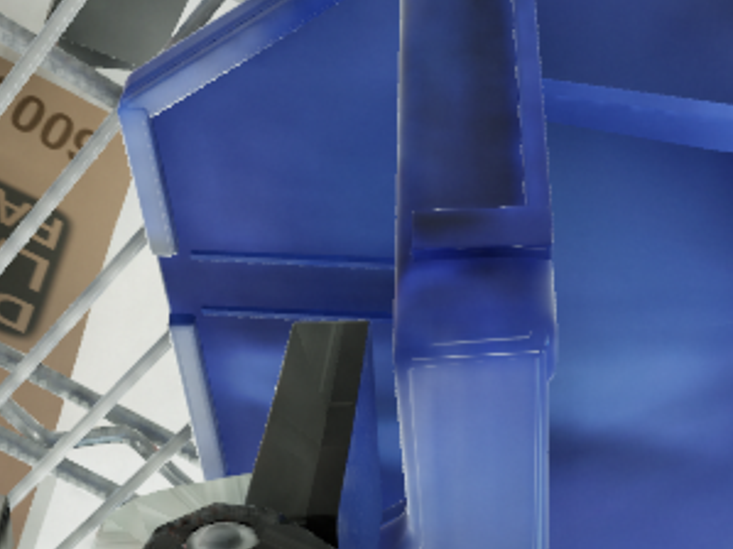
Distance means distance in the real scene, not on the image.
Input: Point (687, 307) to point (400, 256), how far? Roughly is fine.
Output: About 3 centimetres.
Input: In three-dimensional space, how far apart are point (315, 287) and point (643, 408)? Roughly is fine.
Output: About 16 centimetres.
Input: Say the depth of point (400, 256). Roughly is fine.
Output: About 17 centimetres.
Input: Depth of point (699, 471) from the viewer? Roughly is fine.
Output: About 19 centimetres.
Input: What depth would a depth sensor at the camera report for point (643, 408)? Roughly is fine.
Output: About 18 centimetres.
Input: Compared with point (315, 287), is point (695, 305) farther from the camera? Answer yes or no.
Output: No.
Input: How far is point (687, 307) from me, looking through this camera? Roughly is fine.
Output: About 17 centimetres.
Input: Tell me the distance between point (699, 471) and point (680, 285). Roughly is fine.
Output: About 3 centimetres.
